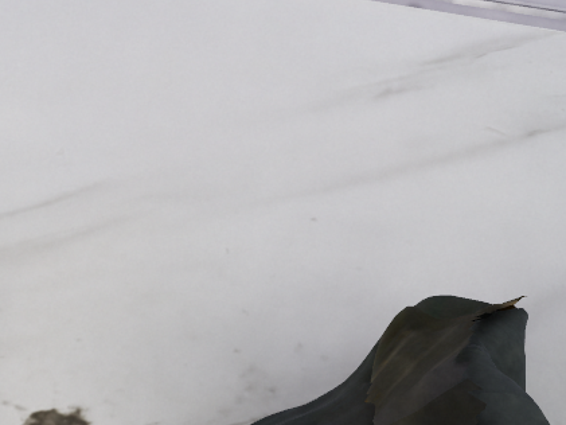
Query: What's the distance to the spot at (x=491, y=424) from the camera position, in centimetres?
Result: The camera is 12.4 cm from the spot at (x=491, y=424).
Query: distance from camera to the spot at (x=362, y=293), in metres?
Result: Its depth is about 0.304 m.
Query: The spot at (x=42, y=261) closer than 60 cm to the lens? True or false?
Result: true
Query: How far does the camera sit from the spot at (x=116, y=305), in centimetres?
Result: Looks like 30.3 cm.
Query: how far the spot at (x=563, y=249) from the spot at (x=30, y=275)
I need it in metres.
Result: Looks like 0.225 m.
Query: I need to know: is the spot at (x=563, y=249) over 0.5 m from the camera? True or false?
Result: false
